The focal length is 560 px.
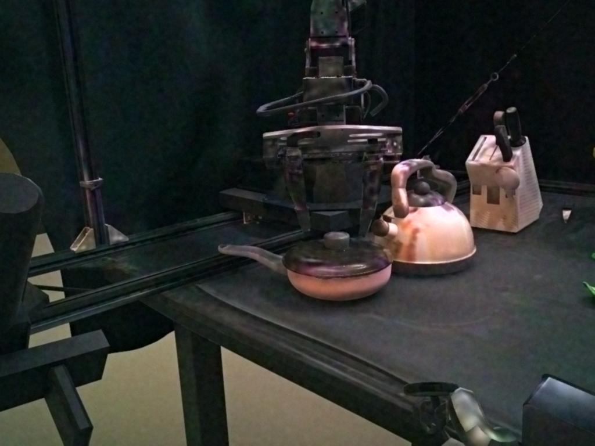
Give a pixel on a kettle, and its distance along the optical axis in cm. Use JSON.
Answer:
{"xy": [417, 233], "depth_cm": 63.0}

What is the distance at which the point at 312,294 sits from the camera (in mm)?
569

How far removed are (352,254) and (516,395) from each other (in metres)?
0.22

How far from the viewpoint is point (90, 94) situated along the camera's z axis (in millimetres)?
735

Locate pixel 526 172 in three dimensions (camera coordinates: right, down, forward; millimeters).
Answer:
(319, -71, 777)

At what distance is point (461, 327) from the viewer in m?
0.51

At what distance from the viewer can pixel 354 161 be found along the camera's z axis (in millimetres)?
622

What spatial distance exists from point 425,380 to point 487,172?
16.76 inches

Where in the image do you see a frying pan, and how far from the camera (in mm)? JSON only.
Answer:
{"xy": [320, 290], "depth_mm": 560}

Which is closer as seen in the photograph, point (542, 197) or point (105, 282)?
point (105, 282)

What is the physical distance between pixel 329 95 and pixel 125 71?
0.36 meters

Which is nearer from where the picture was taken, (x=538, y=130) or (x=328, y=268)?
(x=328, y=268)

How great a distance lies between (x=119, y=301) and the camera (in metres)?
0.59

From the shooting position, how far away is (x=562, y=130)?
1017mm

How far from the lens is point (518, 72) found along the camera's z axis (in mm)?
1055

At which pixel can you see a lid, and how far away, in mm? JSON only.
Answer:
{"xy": [328, 264], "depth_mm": 557}

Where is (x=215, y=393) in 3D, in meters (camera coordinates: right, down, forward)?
(-0.126, 0.261, 0.851)

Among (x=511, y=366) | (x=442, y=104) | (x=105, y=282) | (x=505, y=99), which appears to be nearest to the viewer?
(x=511, y=366)

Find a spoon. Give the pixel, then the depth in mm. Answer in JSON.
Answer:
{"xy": [506, 180], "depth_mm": 720}

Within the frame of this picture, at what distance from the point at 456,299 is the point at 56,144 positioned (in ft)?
1.74

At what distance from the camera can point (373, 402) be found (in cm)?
41.4
